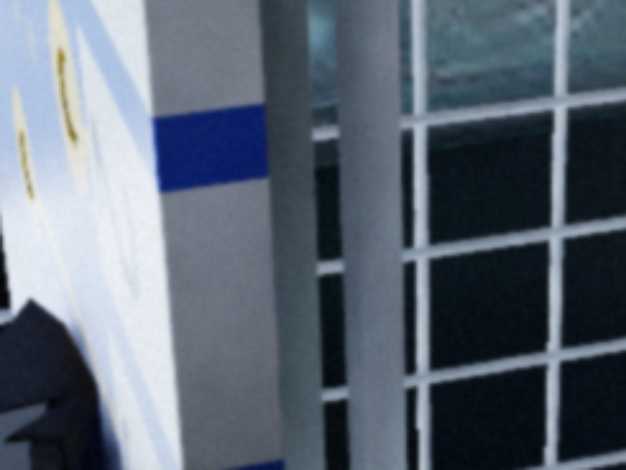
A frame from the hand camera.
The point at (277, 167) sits fourteen centimetres from the camera.
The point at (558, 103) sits thirty-two centimetres from the camera.
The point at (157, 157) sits eleven centimetres from the camera.
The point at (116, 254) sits fourteen centimetres from the camera.
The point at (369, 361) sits fifteen centimetres from the camera.
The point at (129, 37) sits twelve centimetres from the camera.
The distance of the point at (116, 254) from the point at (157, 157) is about three centimetres.
